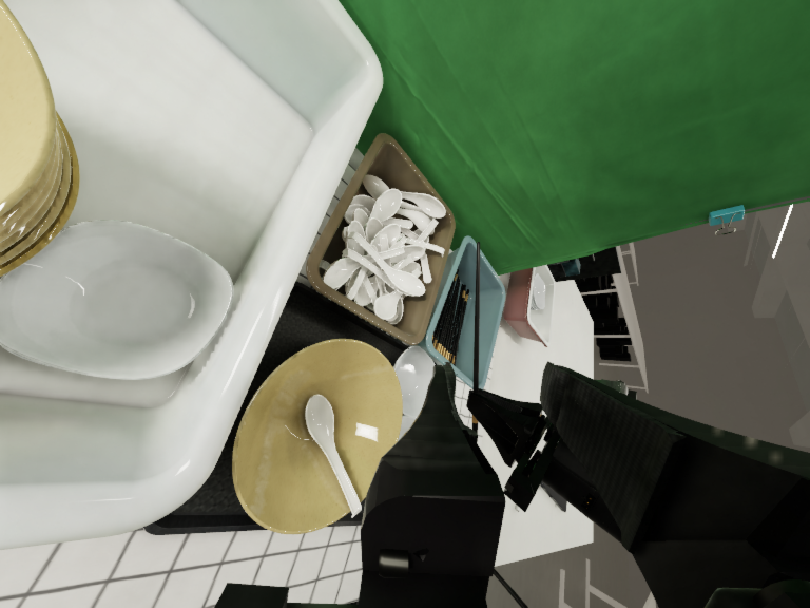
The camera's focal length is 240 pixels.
(1) Which one, up or down in the camera frame, makes the tool point straight at the white spoon seen at column 325, row 429?
Solution: down
(2) how far sideways is the white spoon seen at column 325, row 429 from the tool tip
Give it in millimetres.
Solution: left: 162
(3) If I'm the end effector, what's the offset to point column 404, row 164 from my fingertips (millimetres)?
Solution: left: 50, up: 184, forward: 377
(4) How far off are the gripper fingertips from point column 239, row 394 (millimetres)? Digits only.
Solution: 184
